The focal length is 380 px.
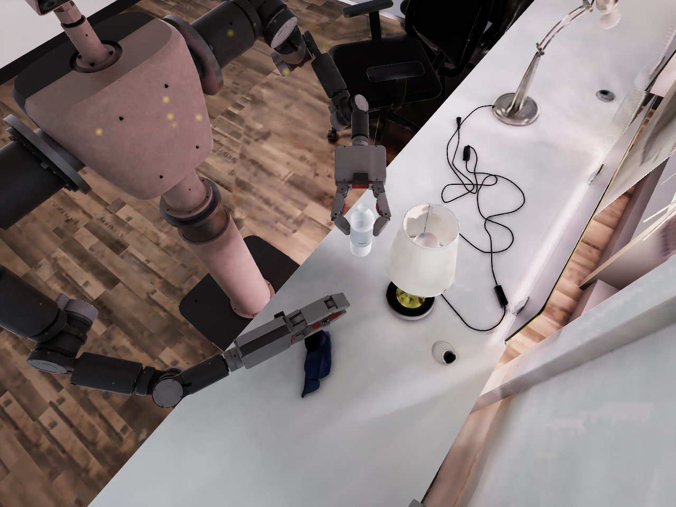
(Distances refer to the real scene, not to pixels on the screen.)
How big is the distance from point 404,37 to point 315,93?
71.0 cm

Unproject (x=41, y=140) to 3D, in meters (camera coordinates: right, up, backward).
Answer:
(-0.486, 0.186, -0.624)

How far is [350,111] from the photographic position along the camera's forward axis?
1147 mm

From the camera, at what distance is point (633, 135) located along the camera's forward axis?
3.350ft

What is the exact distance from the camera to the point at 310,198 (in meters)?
2.210

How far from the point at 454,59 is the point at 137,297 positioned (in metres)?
2.078

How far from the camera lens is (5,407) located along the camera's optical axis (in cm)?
172.9

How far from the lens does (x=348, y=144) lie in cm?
239.8

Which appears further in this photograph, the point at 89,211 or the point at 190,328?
the point at 89,211

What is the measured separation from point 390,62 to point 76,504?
2.541 metres

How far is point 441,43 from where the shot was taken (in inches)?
82.44

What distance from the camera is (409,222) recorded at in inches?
33.88

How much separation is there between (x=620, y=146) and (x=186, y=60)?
118.1 cm

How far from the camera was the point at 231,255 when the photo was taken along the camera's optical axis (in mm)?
1201

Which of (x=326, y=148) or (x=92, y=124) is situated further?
(x=326, y=148)

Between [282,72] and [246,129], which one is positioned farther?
[246,129]

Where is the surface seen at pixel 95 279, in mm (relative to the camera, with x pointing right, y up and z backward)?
(-1292, -136, -2026)
